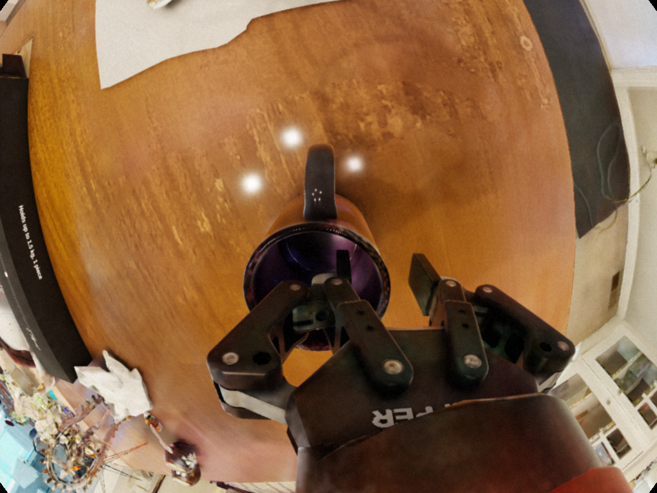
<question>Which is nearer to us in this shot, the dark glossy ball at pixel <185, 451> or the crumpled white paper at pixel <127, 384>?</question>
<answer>the crumpled white paper</answer>
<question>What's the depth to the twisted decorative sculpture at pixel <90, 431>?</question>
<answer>0.257 metres</answer>
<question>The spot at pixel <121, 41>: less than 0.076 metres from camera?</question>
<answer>no</answer>
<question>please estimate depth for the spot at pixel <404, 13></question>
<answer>0.168 metres</answer>
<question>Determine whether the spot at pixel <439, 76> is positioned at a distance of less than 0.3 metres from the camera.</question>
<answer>yes</answer>
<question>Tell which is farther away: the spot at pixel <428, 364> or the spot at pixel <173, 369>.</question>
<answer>the spot at pixel <173, 369></answer>
